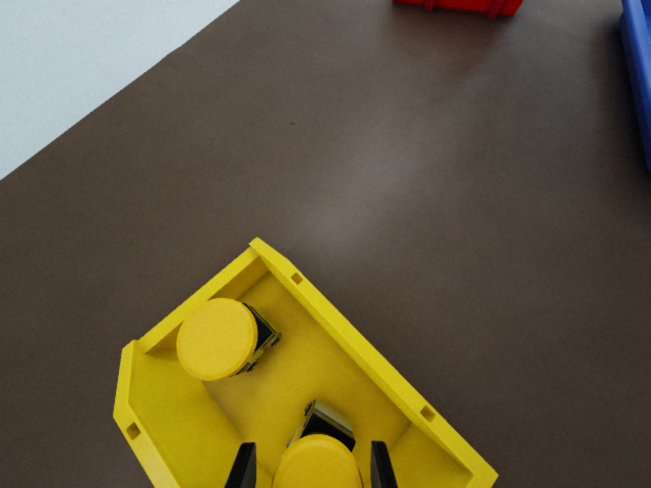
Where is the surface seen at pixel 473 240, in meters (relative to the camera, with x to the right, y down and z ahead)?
(0.137, -0.003, 0.236)

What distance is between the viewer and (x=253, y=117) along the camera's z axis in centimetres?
28.9

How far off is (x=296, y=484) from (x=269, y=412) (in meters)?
0.081

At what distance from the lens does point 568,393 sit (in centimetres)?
19.1

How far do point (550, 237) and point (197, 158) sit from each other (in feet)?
1.166

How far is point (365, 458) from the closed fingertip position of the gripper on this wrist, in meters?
0.078

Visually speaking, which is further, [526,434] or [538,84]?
[538,84]

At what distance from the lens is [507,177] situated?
260 mm

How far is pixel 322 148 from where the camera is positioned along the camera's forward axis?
27.3 centimetres

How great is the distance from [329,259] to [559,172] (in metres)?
0.256

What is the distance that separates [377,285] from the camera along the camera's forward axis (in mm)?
221

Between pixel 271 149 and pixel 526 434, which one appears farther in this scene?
pixel 271 149

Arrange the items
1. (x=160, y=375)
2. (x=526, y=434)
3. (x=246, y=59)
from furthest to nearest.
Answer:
1. (x=246, y=59)
2. (x=526, y=434)
3. (x=160, y=375)

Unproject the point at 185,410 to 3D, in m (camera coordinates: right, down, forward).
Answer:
(-0.083, 0.098, 0.151)

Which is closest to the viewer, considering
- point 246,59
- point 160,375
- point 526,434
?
point 160,375

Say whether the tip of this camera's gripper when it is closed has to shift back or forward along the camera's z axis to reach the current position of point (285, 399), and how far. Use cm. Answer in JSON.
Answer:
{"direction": "forward", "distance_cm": 6.5}

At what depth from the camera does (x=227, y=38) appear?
0.331 metres

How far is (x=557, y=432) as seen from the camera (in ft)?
0.599

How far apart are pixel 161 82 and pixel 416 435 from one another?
424mm

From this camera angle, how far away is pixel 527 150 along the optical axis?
0.894 feet

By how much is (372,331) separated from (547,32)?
1.516 ft

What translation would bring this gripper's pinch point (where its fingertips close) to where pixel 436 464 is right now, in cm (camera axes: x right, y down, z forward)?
(6.4, 1.7, 1.4)

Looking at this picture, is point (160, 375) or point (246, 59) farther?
point (246, 59)

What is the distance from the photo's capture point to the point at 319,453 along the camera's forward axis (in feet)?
0.366

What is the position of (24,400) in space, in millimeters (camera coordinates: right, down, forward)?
(-224, 116, 190)

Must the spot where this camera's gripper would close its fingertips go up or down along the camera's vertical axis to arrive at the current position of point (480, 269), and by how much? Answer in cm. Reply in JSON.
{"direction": "up", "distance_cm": 7.5}

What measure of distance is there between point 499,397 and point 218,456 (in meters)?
0.196
